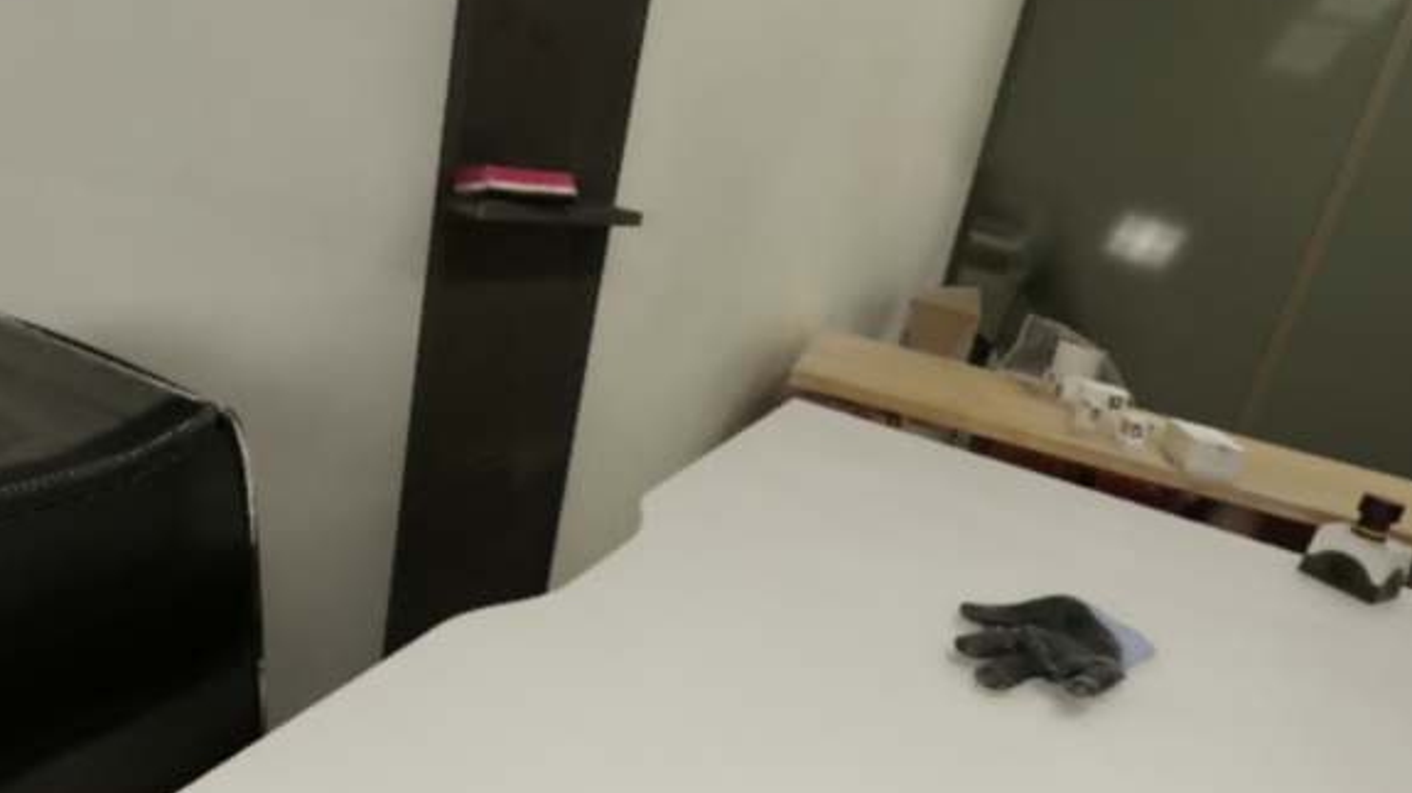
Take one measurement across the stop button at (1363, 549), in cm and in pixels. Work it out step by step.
Physical span ≈ 10.6 cm
Edge pixels: (1343, 591), (1389, 498)
Apparent span = √((1389 - 1343)² + (591 - 498)²) = 104 px
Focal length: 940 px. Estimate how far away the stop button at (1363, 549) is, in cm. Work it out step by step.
Distance from the camera = focal length · physical span / apparent span = 940 · 10.6 / 104 = 95.8 cm
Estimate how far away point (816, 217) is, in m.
1.912
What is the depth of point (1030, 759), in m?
0.537
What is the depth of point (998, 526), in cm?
91.6
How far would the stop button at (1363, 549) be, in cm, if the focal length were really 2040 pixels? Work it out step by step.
Distance from the camera = focal length · physical span / apparent span = 2040 · 10.6 / 104 = 207.9 cm
